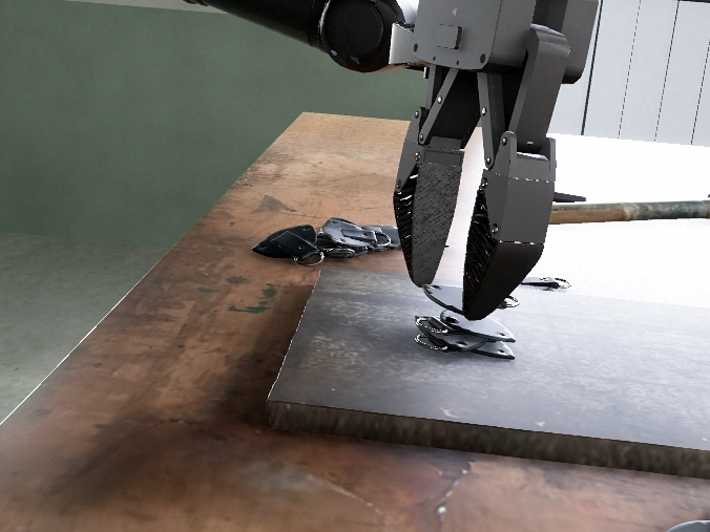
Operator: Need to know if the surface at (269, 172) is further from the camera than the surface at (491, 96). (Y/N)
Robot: Y.
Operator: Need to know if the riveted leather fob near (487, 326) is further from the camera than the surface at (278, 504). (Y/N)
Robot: Y.
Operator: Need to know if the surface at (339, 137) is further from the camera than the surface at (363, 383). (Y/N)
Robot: Y.
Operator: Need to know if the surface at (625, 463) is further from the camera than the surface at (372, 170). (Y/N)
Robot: N.
